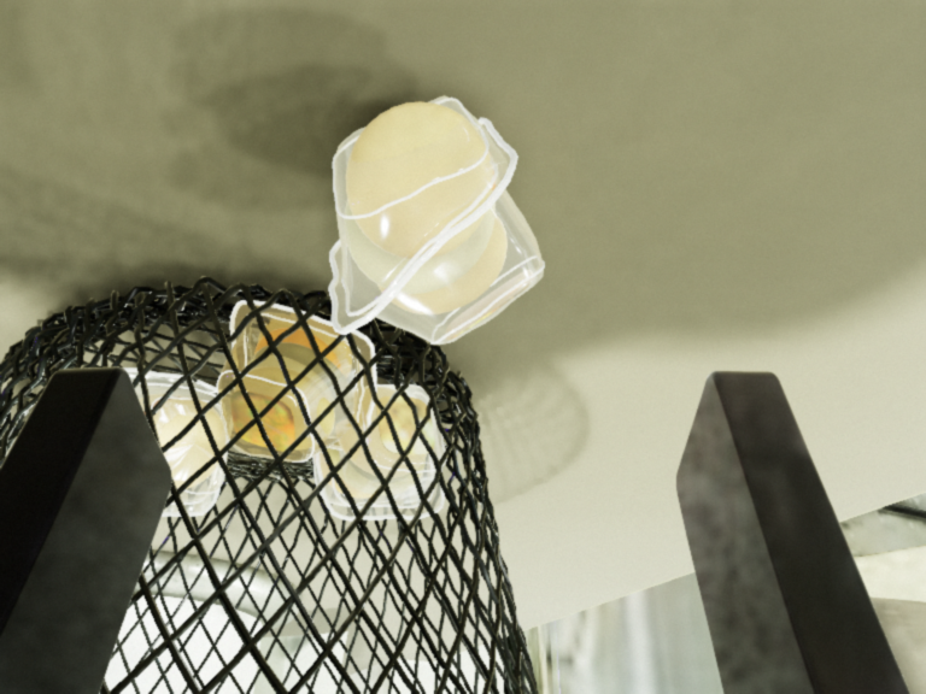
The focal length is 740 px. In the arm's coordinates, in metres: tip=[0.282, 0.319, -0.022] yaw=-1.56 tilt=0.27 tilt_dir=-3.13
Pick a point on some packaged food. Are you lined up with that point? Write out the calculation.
Packaged food: at (406, 239)
Going straight down, the gripper lands at: (432, 55)
Gap right in the image ≈ -0.004 m
Gap up in the image ≈ -0.009 m
Image right, in the arm's axes = (cos(yaw), sin(yaw)) = (cos(-1.56), sin(-1.56)) = (0.011, -1.000)
Image up, in the arm's axes = (-sin(yaw), cos(yaw)) = (1.000, 0.011)
Move = gap right × image right + gap up × image up = -0.004 × (0.011, -1.000) + (-0.009) × (1.000, 0.011) = (-0.009, 0.004) m
Target = tip + move = (0.282, 0.319) + (-0.009, 0.004) = (0.273, 0.323) m
Length of the move = √((-0.009)² + 0.004²) = 0.010 m
Lined up (within 0.02 m)? 0.010 < 0.02, so yes
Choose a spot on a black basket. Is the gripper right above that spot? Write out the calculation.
Black basket: at (10, 363)
Going straight down, the gripper lands at: (432, 55)
Gap right in the image ≈ -0.107 m
Gap up in the image ≈ -0.077 m
Image right, in the arm's axes = (cos(yaw), sin(yaw)) = (cos(-1.56), sin(-1.56)) = (0.011, -1.000)
Image up, in the arm's axes = (-sin(yaw), cos(yaw)) = (1.000, 0.011)
Move = gap right × image right + gap up × image up = -0.107 × (0.011, -1.000) + (-0.077) × (1.000, 0.011) = (-0.078, 0.106) m
Target = tip + move = (0.282, 0.319) + (-0.078, 0.106) = (0.204, 0.425) m
Length of the move = √((-0.078)² + 0.106²) = 0.132 m
Lined up (within 0.02 m)? 0.132 ≥ 0.02, so no
